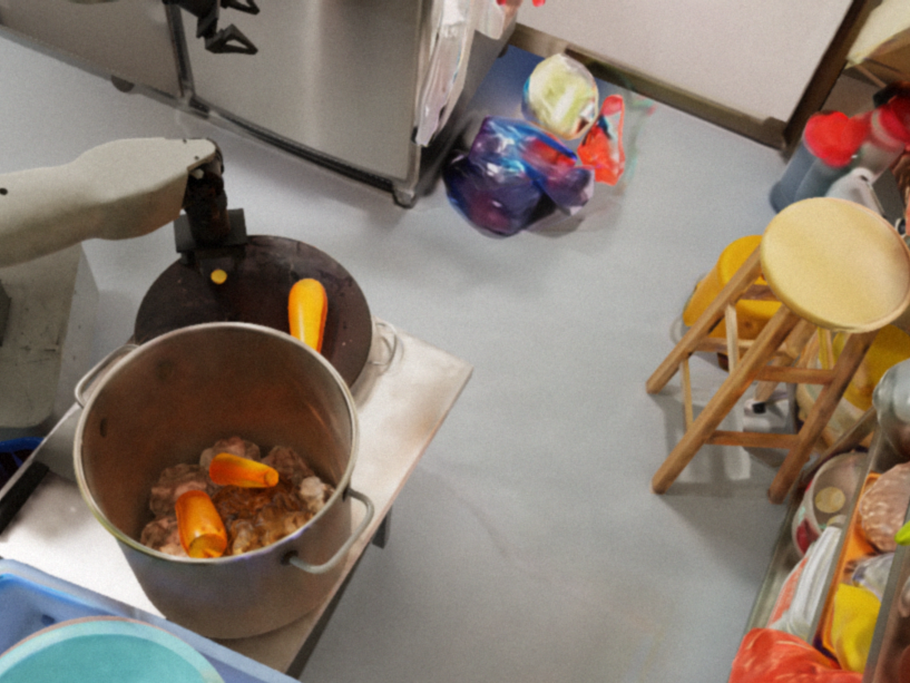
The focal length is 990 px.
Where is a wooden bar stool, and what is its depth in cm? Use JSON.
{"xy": [822, 246], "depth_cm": 174.1}
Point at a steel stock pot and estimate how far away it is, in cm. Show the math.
Location: (149, 394)
Edges: (181, 328), (272, 630)
Apparent span = √((272 − 181)² + (630 − 328)²) = 315 px
True span ≈ 40.0 cm
Distance = focal length × true span ÷ apparent span = 990 × 40.0 ÷ 315 = 125.7 cm
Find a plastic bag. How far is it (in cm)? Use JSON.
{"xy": [564, 93], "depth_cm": 249.0}
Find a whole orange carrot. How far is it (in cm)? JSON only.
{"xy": [305, 294], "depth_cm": 146.9}
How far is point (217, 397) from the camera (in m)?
1.308
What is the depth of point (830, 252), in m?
1.735
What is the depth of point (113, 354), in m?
1.196
